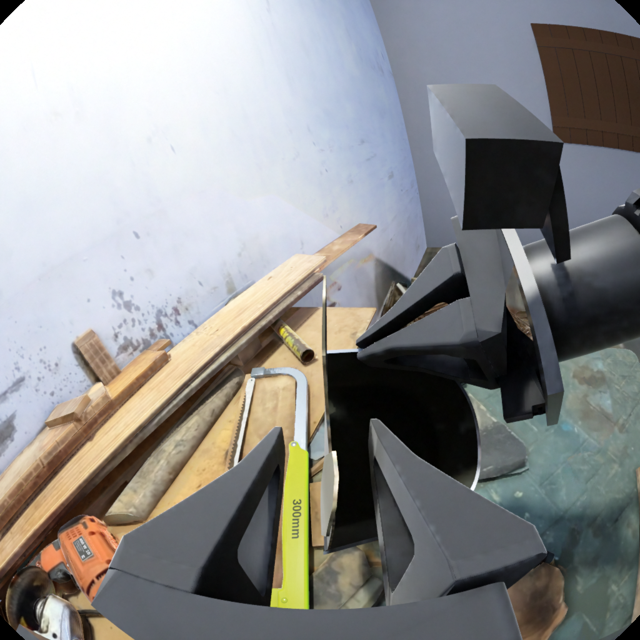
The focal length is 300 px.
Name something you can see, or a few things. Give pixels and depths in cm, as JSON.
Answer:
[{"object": "yellow green hacksaw", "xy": [299, 578], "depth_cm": 19.7}, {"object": "orange brown board", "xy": [157, 357], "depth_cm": 43.4}, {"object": "small block", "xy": [70, 408], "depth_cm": 31.4}, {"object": "long wooden plank", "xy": [271, 317], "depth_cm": 53.4}]

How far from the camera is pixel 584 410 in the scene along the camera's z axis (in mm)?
265

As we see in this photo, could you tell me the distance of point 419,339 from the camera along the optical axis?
0.414 feet

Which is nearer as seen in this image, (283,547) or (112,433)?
(283,547)

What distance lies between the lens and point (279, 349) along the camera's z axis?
553 mm

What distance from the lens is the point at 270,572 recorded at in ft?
0.24

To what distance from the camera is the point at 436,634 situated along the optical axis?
2.4 cm

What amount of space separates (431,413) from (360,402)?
5.7cm

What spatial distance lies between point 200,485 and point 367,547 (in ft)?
0.73

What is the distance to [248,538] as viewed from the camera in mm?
79

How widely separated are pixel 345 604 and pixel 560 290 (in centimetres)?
28.7

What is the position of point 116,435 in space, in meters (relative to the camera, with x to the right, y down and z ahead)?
(-0.277, 0.158, 0.322)

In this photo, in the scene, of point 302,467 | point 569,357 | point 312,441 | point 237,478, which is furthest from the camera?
point 312,441

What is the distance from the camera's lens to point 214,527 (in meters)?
0.05

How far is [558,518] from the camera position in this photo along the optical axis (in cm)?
18.2

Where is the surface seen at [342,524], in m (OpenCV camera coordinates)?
(0.015, 0.136, 0.166)

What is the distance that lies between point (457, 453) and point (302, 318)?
1.614 feet

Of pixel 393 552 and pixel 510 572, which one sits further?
pixel 393 552
